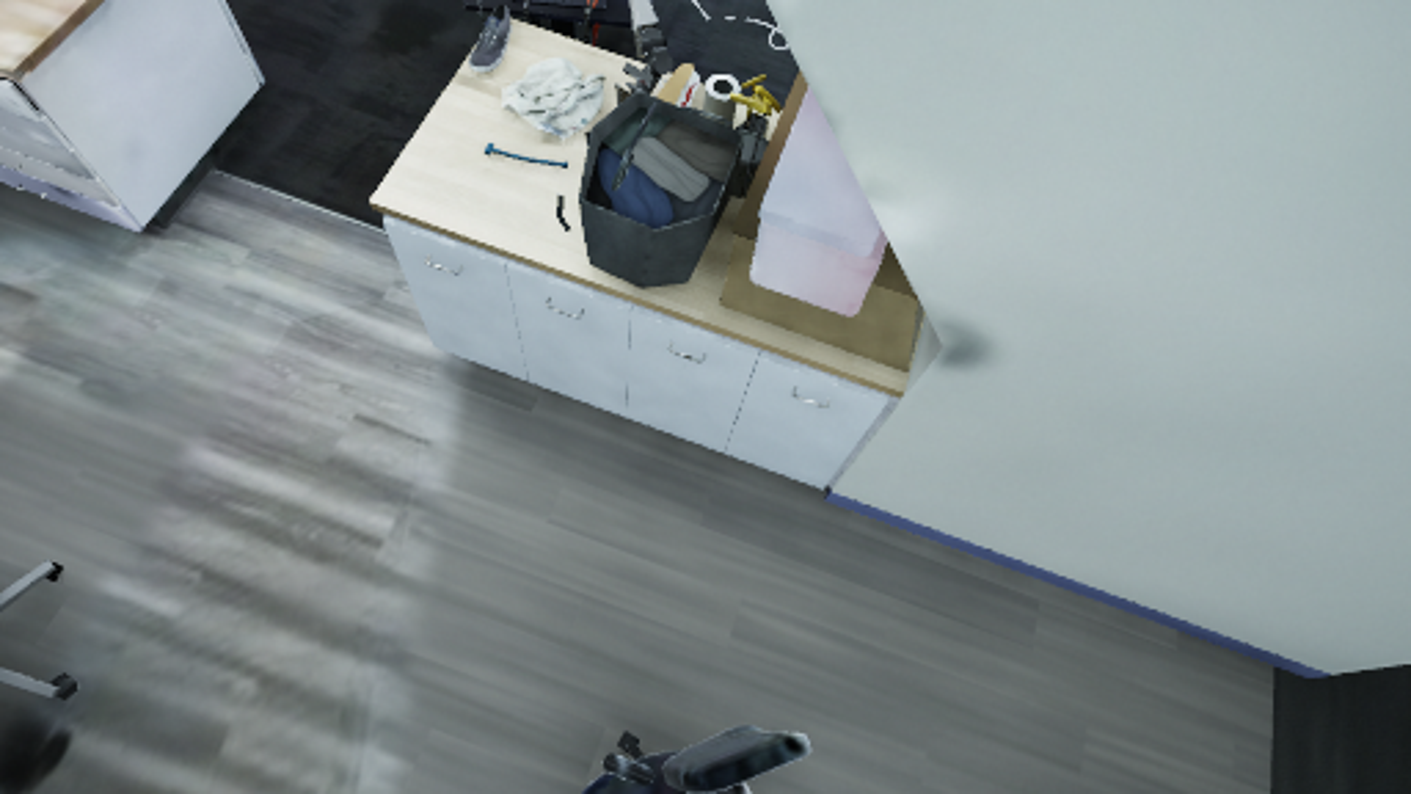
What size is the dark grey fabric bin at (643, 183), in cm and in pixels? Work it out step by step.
Real size ≈ 46.9 cm
Opposite edges: (622, 277), (676, 105)
Size in the image = √((676 − 622)² + (277 − 105)²) = 180 px
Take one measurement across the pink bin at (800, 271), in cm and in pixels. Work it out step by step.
Real size ≈ 25.8 cm
Opposite edges: (755, 251), (875, 275)
Size in the image = √((875 − 755)² + (275 − 251)²) = 122 px
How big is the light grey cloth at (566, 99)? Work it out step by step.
Real size ≈ 25.8 cm
Opposite edges: (521, 79), (597, 114)
Size in the image = √((597 − 521)² + (114 − 79)²) = 84 px
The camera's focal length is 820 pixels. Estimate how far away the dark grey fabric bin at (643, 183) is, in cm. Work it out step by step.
Distance from the camera = focal length × real size / size in the image = 820 × 46.9 / 180 = 213.7 cm
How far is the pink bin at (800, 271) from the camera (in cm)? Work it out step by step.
Distance from the camera = focal length × real size / size in the image = 820 × 25.8 / 122 = 173.4 cm
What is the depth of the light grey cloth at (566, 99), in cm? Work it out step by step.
Distance from the camera = focal length × real size / size in the image = 820 × 25.8 / 84 = 251.9 cm
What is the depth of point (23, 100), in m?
2.394
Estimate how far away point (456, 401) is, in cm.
296.7
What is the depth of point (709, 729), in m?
2.591
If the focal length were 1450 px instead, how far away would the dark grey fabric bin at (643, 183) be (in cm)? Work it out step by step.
Distance from the camera = focal length × real size / size in the image = 1450 × 46.9 / 180 = 377.8 cm
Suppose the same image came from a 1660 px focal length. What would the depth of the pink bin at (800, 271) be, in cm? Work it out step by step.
Distance from the camera = focal length × real size / size in the image = 1660 × 25.8 / 122 = 351.0 cm
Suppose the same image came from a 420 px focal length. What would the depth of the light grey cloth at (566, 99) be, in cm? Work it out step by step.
Distance from the camera = focal length × real size / size in the image = 420 × 25.8 / 84 = 129.0 cm
